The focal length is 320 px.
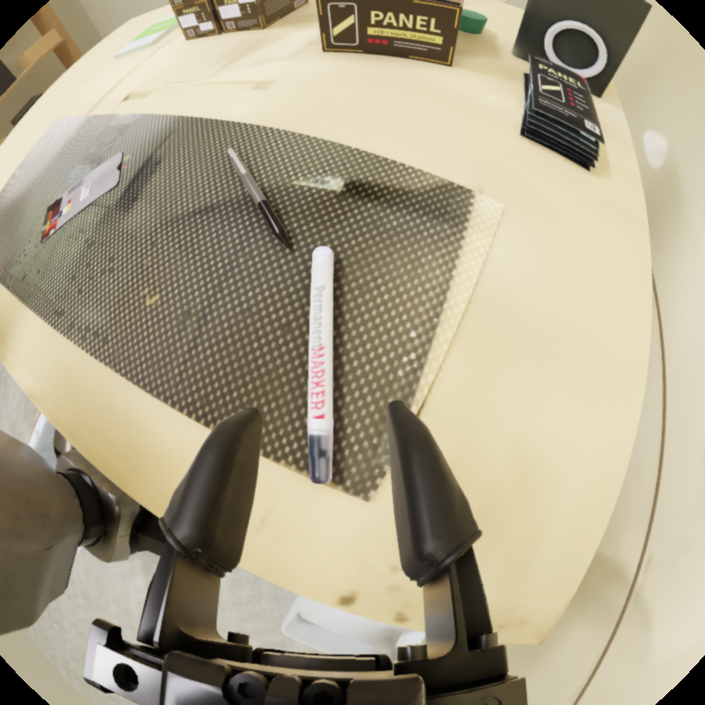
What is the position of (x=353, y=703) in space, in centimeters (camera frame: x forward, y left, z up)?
(2.2, 0.0, -4.3)

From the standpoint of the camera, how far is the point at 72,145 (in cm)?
30.3

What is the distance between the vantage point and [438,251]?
22.3 centimetres

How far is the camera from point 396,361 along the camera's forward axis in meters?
0.21

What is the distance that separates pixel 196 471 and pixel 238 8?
67.3cm

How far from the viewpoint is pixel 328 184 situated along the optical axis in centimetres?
24.0

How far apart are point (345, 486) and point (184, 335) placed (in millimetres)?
159

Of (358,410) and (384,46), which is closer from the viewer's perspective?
(358,410)

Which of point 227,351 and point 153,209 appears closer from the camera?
point 227,351

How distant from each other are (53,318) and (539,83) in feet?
1.94

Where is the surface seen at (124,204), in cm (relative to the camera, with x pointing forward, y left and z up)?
(25.5, 24.3, 15.8)

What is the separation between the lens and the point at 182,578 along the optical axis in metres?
0.05

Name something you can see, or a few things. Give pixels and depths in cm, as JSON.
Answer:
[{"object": "box", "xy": [198, 26], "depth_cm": 32.3}, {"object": "white marker", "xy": [319, 294], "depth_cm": 20.4}, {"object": "black packet", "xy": [554, 93], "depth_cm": 22.0}]

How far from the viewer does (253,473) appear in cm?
8.6

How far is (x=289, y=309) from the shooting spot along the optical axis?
219 mm

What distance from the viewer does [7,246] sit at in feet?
0.89

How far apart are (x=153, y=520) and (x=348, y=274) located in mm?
352
